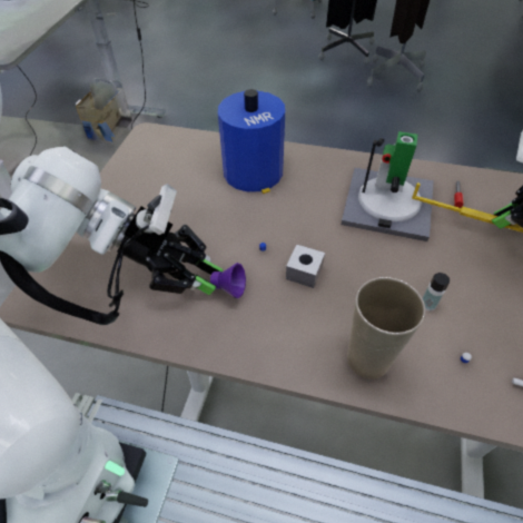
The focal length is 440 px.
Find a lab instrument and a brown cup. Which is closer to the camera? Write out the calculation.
Lab instrument: pixel (392, 206), depth ≈ 88.2 cm
Brown cup: pixel (380, 322), depth ≈ 67.6 cm
Depths: 67.6 < 88.2
Closer to the camera: brown cup
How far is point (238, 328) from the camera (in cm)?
74.5
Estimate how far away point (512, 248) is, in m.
0.84
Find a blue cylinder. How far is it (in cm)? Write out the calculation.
Position in the image: (244, 151)
Edge pixels: (251, 89), (251, 191)
Size in pixels = 191 - 89 = 102 px
True size ≈ 20.7 cm
Distance = focal length × true size / size in pixels = 440 × 20.7 / 102 = 89.3 cm
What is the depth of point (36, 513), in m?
0.58
